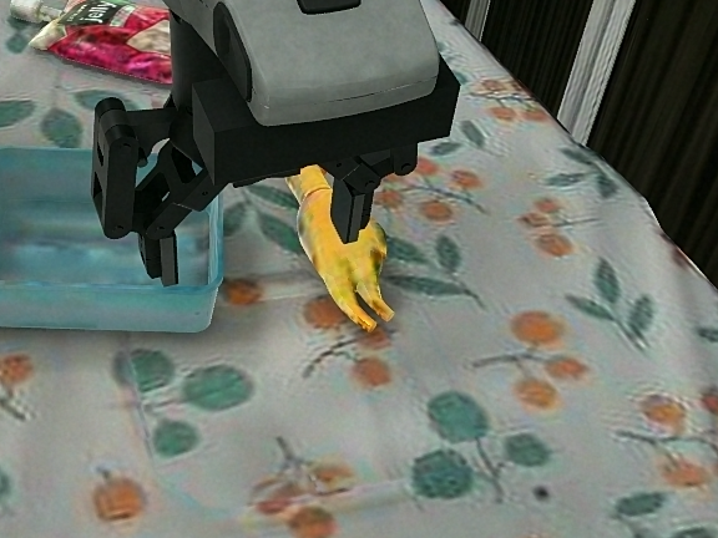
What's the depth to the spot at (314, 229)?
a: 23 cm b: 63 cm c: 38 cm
b
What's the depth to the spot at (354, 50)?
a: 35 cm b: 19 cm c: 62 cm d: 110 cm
a
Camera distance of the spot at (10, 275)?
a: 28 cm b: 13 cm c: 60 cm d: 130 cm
c
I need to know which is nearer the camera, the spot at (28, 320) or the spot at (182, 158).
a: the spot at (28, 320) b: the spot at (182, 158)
b
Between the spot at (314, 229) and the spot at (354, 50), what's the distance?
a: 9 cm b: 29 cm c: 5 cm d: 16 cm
b
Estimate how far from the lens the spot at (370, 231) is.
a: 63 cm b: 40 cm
a
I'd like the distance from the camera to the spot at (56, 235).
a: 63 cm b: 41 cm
a
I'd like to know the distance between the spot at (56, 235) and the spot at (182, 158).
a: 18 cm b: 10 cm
a
